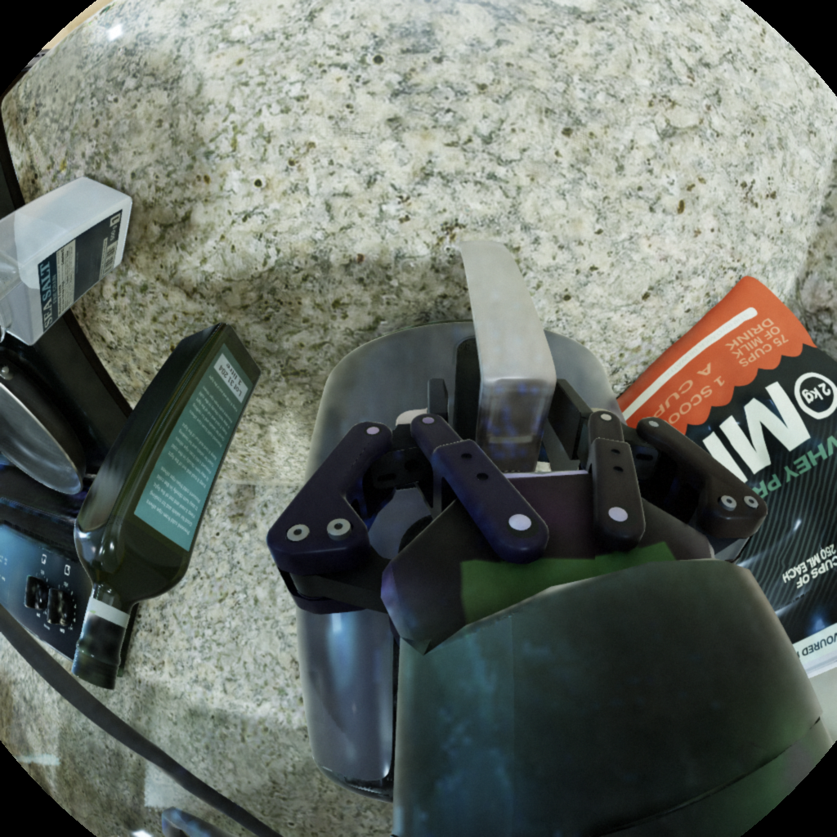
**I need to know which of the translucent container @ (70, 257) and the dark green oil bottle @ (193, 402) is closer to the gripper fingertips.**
My pick is the dark green oil bottle.

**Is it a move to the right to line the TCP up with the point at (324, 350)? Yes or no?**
no

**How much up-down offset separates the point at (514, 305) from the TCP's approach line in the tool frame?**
Roughly 42 millimetres up.

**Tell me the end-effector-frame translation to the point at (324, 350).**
It's 128 millimetres left, 28 millimetres down and 155 millimetres forward.

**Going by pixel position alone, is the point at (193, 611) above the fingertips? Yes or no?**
No.

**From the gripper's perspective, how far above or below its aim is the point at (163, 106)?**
199 millimetres up in the tool frame.

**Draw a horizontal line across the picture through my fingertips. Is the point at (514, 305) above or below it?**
The point at (514, 305) appears above the fingertips in the picture.

